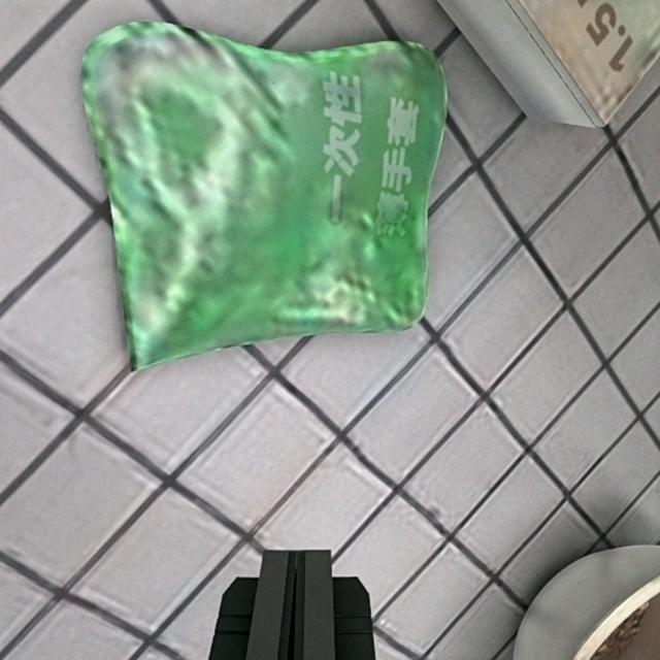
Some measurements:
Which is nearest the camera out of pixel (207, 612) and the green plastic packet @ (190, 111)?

the green plastic packet @ (190, 111)

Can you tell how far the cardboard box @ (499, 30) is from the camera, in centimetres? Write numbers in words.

twenty-two centimetres

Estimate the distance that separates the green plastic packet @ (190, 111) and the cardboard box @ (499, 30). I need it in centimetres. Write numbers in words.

nine centimetres

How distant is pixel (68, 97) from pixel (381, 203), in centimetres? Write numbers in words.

nine centimetres

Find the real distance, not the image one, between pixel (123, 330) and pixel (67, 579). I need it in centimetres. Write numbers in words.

eight centimetres

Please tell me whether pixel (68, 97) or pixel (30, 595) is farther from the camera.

pixel (30, 595)

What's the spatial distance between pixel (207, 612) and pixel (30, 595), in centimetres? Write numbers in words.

six centimetres

